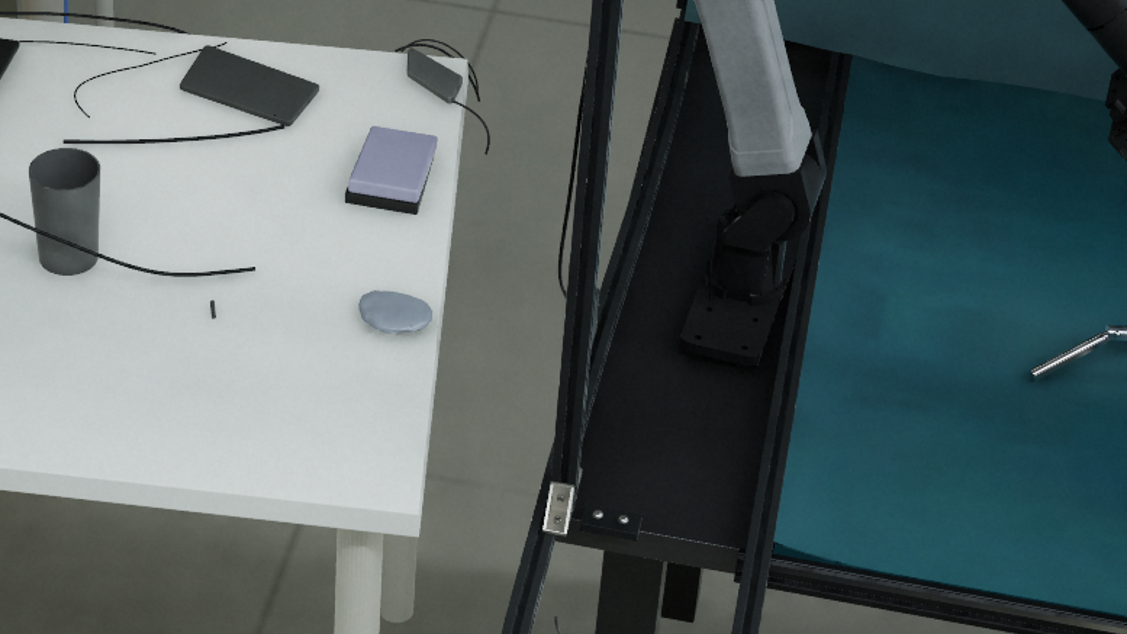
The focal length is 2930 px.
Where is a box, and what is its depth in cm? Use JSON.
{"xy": [406, 163], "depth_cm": 266.4}
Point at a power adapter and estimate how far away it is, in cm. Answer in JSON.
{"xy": [446, 87], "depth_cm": 279.1}
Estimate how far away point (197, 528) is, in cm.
335.6
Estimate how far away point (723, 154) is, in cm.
270.9
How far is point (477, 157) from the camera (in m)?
3.942
